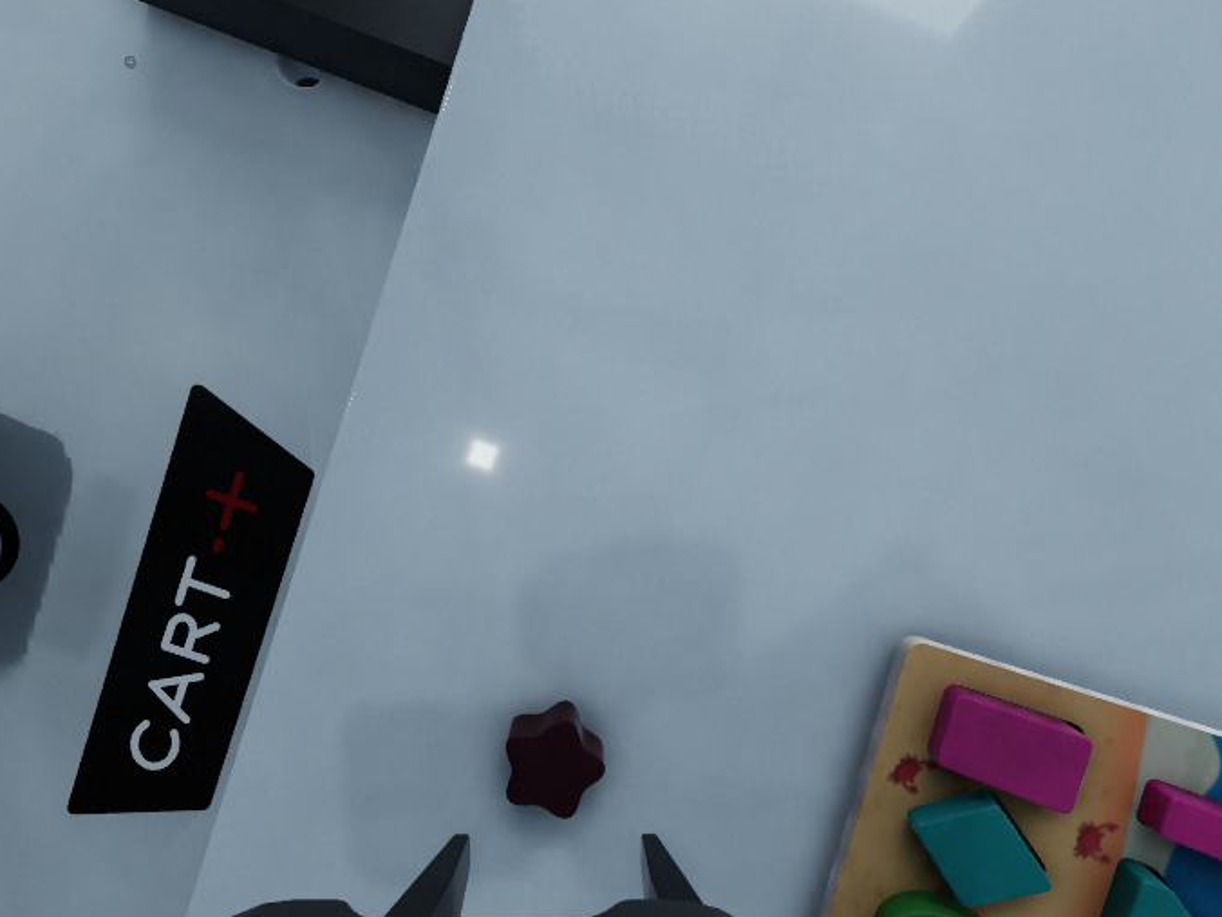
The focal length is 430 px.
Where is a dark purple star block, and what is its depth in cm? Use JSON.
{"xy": [543, 764], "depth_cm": 13.6}
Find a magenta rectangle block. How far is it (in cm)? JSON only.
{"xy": [1029, 737], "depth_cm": 12.2}
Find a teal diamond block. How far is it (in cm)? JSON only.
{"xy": [995, 872], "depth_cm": 12.4}
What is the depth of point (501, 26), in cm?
13.5
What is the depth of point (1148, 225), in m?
0.141
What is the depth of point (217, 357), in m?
0.183
